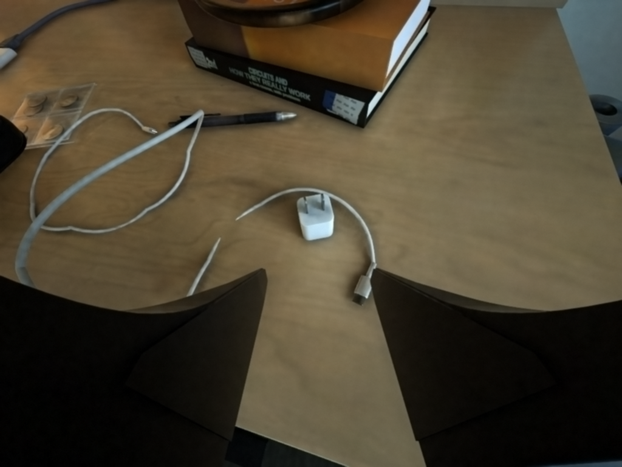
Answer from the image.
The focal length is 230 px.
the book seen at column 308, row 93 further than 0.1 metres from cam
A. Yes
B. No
A.
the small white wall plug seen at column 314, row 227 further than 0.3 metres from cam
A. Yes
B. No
B.
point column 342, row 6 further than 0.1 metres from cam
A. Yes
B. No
A.
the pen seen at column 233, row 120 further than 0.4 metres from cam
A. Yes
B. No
B.
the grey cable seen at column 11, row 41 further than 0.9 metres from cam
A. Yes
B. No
B.
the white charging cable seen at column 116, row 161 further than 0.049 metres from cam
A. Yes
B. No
A.
